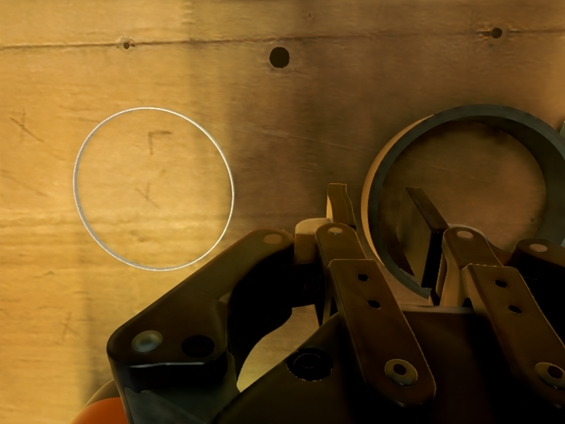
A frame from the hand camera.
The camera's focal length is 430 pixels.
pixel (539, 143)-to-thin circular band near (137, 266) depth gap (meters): 0.044
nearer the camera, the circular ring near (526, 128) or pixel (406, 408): pixel (406, 408)
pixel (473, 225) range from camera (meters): 0.193
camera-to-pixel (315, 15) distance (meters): 0.181
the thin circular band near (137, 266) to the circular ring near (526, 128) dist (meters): 0.182
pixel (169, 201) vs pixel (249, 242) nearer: pixel (249, 242)
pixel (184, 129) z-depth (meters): 0.197
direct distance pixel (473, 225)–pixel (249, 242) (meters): 0.123
